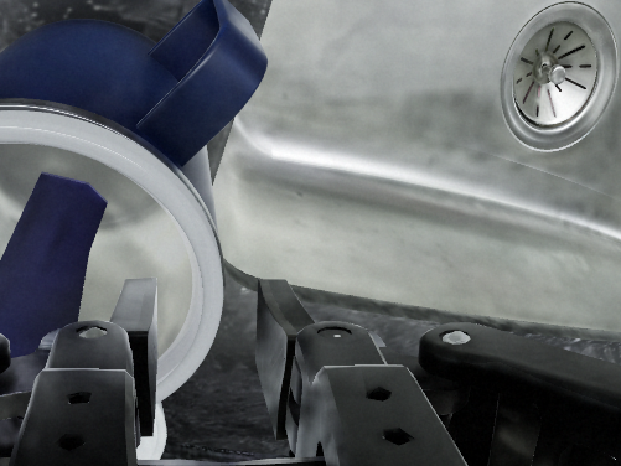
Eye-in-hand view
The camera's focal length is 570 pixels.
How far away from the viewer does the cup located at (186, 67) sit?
Estimated at 17.1 centimetres.
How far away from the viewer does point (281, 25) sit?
Estimated at 33.9 centimetres.
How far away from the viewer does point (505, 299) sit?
Estimated at 35.4 centimetres.
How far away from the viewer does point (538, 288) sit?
Estimated at 37.9 centimetres.
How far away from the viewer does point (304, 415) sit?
Estimated at 7.7 centimetres.
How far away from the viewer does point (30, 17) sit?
Estimated at 17.5 centimetres.
